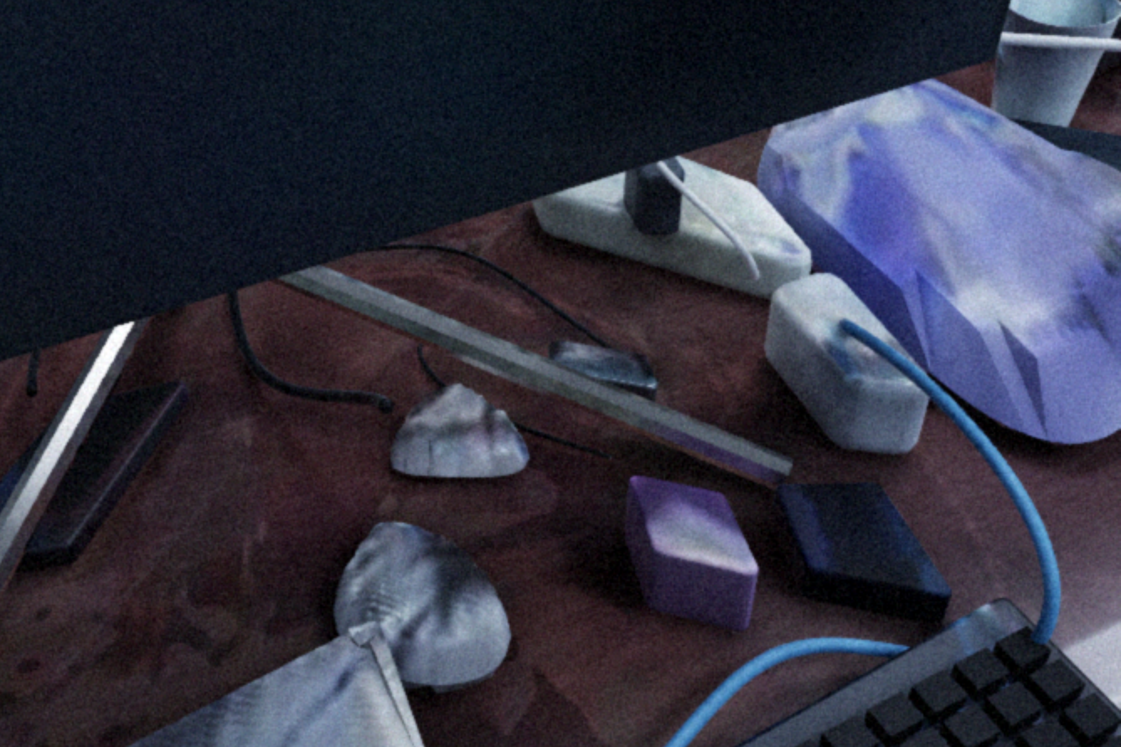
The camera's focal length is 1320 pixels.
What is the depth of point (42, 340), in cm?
49.0
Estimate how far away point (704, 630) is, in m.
0.535
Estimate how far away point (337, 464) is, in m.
0.613
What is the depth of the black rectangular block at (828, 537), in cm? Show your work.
True size ≈ 6.5 cm
Edge pixels: (774, 527), (929, 558)
Apparent size = √((929 - 774)² + (558 - 527)²) = 158 px
Depth = focal length × true size / apparent size = 1320 × 6.5 / 158 = 54.3 cm
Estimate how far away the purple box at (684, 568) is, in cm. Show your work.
True size ≈ 5.2 cm
Edge pixels: (675, 614), (702, 489)
Apparent size = √((702 - 675)² + (614 - 489)²) = 128 px
Depth = focal length × true size / apparent size = 1320 × 5.2 / 128 = 53.6 cm
